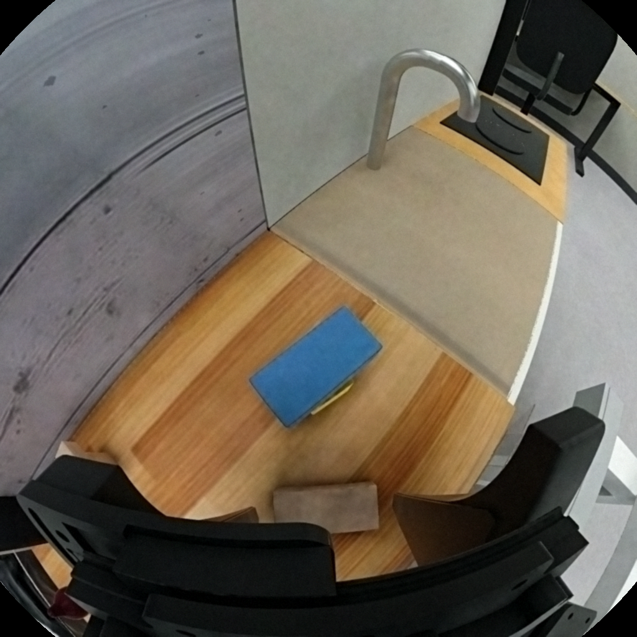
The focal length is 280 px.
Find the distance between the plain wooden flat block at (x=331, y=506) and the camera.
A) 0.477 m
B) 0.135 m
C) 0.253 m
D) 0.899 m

B

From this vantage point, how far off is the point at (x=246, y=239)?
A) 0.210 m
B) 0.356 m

A

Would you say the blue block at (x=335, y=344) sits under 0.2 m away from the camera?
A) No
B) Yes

B

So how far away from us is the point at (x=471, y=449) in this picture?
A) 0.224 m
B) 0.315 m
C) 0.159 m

C

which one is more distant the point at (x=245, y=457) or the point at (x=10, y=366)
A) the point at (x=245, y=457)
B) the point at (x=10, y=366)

A

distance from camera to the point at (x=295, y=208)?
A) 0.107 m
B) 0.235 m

B

